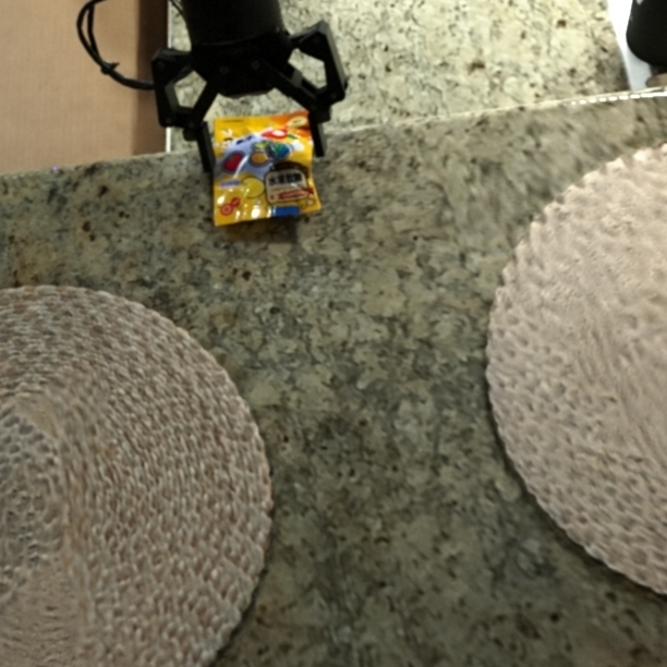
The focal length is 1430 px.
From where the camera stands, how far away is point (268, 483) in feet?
3.515

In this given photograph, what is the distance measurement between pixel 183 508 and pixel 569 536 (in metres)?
0.282

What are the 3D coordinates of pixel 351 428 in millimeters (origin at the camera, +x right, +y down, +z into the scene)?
(13, 72, 1089)

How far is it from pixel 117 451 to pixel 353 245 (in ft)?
0.822

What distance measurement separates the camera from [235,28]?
3.536 feet

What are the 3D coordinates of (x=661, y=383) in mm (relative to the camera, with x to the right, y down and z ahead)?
(244, 37, 1084)

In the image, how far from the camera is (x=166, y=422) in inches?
43.16

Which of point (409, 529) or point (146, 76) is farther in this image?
point (146, 76)

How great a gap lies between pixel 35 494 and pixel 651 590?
1.497ft

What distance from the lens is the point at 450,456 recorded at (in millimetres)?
1076

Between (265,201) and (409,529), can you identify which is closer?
(409,529)

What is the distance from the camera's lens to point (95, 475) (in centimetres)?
108.2

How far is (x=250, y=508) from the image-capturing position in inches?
41.88

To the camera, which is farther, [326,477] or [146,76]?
[146,76]

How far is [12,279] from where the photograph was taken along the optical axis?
3.807 feet

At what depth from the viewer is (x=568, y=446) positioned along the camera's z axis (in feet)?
3.505

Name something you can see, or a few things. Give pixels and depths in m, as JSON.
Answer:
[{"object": "round placemat", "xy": [17, 478], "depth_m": 1.085}, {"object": "yellow sachet", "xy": [246, 180], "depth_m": 1.164}]

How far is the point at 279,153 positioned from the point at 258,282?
0.110m
